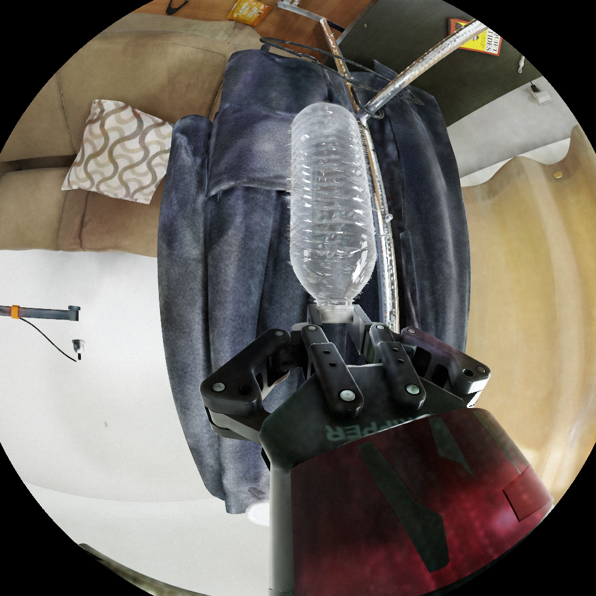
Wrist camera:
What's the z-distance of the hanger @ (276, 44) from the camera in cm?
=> ~24.6 centimeters
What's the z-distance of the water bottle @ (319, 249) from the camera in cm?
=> ~13.8 centimeters
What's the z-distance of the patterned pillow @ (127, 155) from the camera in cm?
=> ~51.7 centimeters
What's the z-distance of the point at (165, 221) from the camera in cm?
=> ~23.3 centimeters
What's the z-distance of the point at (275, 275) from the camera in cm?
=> ~27.2 centimeters
